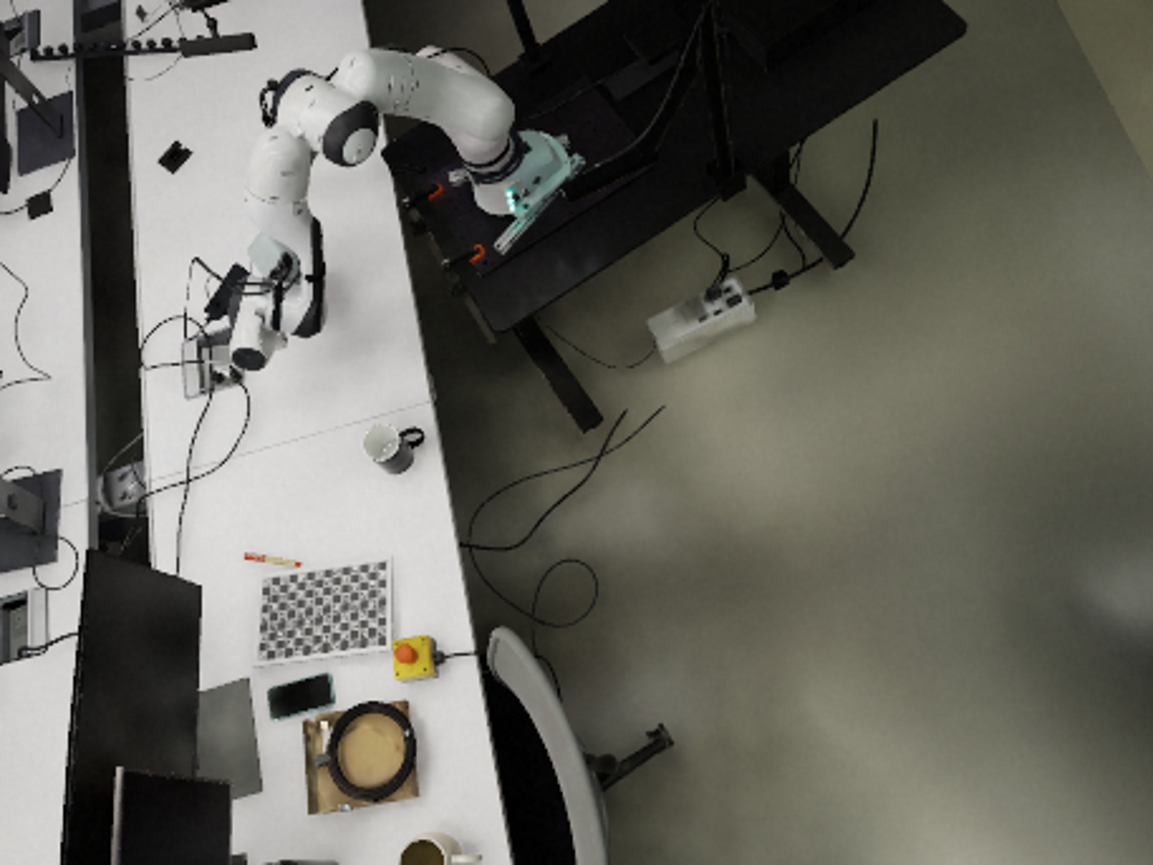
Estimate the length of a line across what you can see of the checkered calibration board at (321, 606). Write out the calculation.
Real size ≈ 19.9 cm
Edges: (317, 565), (328, 658)
Size in the image = sqrt((328 - 317)^2 + (658 - 565)^2) = 94 px
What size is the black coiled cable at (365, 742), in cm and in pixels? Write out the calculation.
Real size ≈ 18.1 cm
Edges: (365, 701), (365, 801)
Size in the image = 801 - 701 = 100 px
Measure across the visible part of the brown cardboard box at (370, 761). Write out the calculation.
Real size ≈ 13.6 cm
Edges: (370, 714), (370, 789)
Size in the image = 789 - 714 = 75 px
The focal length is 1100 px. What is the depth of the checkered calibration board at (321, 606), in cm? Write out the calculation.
Depth = focal length * real size / size in the image = 1100 * 19.9 / 94 = 232.9 cm
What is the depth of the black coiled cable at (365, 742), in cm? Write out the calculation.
Depth = focal length * real size / size in the image = 1100 * 18.1 / 100 = 199.1 cm
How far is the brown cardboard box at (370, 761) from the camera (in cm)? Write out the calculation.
Depth = focal length * real size / size in the image = 1100 * 13.6 / 75 = 199.5 cm
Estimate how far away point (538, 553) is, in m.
2.958
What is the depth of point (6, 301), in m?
2.813
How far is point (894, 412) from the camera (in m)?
2.840
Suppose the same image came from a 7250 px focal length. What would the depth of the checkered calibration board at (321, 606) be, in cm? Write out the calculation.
Depth = focal length * real size / size in the image = 7250 * 19.9 / 94 = 1534.8 cm
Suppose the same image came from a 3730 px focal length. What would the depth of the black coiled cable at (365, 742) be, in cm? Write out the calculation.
Depth = focal length * real size / size in the image = 3730 * 18.1 / 100 = 675.1 cm
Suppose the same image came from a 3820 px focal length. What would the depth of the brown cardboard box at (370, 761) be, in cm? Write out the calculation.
Depth = focal length * real size / size in the image = 3820 * 13.6 / 75 = 692.7 cm
